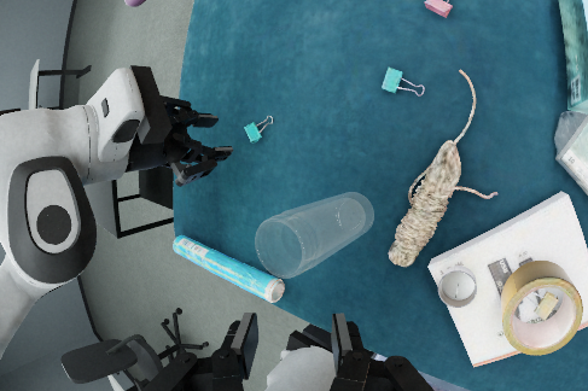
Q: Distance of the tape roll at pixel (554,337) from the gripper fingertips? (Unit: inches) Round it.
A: 12
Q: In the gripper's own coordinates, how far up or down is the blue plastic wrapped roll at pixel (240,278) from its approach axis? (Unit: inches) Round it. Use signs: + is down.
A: +5
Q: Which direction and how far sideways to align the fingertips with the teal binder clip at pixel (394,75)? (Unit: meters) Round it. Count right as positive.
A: +0.12
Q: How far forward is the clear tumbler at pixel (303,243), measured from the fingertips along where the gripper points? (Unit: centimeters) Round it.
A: 11
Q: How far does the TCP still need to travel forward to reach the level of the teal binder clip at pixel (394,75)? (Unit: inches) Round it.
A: 9
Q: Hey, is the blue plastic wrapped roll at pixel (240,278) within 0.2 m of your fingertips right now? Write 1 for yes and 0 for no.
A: 0
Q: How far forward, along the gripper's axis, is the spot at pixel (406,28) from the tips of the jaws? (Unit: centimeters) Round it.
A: 24
